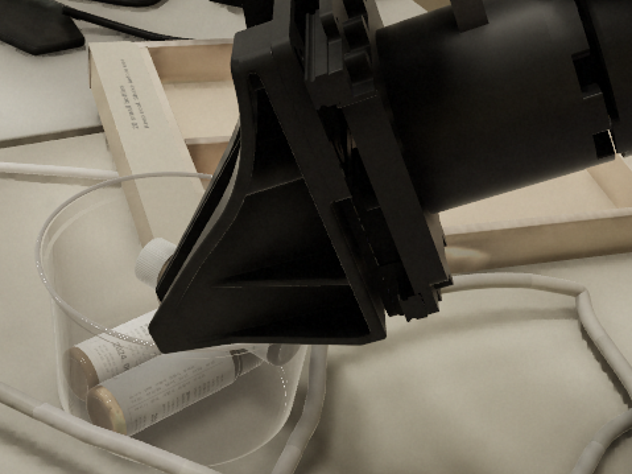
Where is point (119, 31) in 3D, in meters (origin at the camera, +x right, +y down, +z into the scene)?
(-0.132, -0.138, 0.728)

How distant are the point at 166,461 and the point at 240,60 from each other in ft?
0.56

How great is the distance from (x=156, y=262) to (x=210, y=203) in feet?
0.37

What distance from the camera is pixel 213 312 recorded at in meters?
0.35

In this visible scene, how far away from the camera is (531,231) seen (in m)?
0.56

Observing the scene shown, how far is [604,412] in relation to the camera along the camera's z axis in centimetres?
48.8

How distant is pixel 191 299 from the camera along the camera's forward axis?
34.7cm

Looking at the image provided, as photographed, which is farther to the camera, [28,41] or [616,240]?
[28,41]

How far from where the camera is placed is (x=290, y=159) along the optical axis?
0.30m

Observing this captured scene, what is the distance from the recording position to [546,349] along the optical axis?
0.52 meters

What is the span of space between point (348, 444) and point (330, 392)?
31 mm

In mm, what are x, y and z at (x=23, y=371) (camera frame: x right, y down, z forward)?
(-125, 57, 458)

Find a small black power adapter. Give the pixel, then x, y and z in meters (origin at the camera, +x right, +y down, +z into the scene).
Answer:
[33, 21], at (-0.187, -0.142, 0.715)

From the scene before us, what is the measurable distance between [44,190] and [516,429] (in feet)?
0.89

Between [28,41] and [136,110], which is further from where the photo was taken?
[28,41]

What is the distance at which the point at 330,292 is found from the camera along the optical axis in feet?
1.12

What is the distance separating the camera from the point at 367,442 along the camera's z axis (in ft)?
1.48
